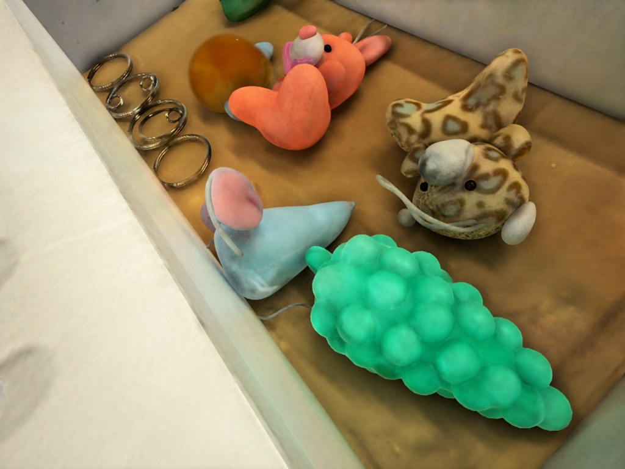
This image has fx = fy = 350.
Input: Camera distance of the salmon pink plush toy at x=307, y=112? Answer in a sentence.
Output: Its depth is about 14.4 cm.
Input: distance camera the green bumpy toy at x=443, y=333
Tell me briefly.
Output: Roughly 9.3 cm from the viewpoint.
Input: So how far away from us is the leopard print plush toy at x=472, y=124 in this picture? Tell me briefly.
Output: About 12.4 cm.
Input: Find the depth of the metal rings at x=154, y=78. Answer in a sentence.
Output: That's 22.6 cm.
